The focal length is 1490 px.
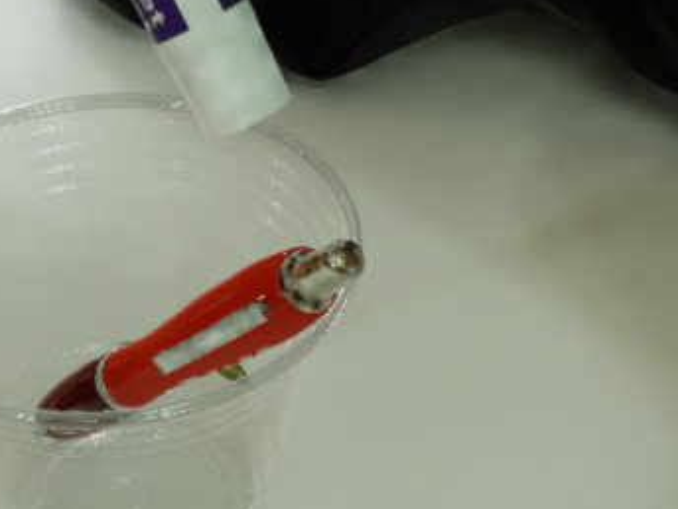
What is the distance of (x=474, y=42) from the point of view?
0.470 meters

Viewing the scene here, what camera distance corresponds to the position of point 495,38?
0.472 meters

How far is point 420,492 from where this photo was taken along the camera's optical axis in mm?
325

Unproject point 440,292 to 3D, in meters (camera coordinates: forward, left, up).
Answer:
(0.377, -0.026, -0.010)

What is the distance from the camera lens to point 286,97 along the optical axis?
245 millimetres

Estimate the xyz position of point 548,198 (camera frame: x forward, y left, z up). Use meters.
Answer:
(0.409, -0.057, 0.015)

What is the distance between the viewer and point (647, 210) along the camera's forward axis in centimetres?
40.6

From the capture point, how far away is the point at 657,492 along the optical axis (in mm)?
327

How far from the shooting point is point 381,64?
18.08 inches

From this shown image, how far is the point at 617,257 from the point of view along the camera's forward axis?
39.0 centimetres

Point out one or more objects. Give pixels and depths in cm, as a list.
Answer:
- marker [219, 60]: 23.8 cm
- red pen [296, 279]: 21.9 cm
